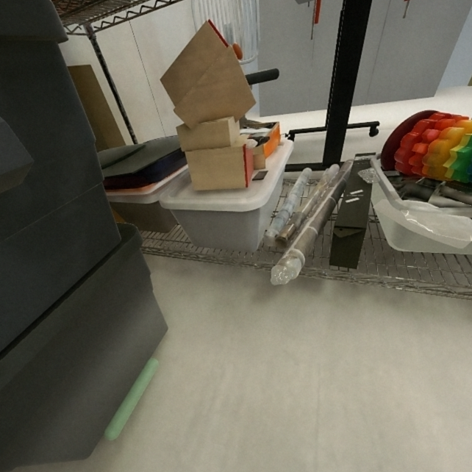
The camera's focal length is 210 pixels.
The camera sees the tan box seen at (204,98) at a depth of 39.9 cm.
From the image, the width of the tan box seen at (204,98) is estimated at 18.1 cm.
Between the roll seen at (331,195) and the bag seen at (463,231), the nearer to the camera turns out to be the bag.
